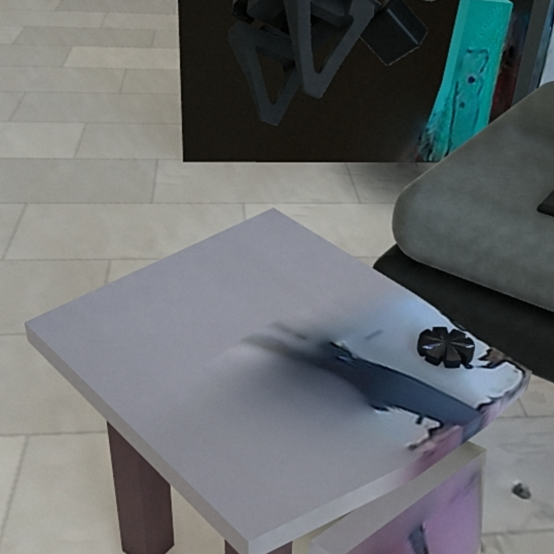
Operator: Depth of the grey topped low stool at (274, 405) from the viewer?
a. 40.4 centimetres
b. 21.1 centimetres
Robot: a. 40.4 centimetres
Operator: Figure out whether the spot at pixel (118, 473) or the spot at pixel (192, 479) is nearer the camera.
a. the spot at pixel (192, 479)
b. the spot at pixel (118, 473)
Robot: a. the spot at pixel (192, 479)
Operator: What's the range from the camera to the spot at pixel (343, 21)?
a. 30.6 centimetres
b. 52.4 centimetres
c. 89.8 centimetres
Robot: b. 52.4 centimetres
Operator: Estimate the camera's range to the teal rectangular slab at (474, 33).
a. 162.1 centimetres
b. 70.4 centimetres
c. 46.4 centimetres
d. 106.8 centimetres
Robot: d. 106.8 centimetres
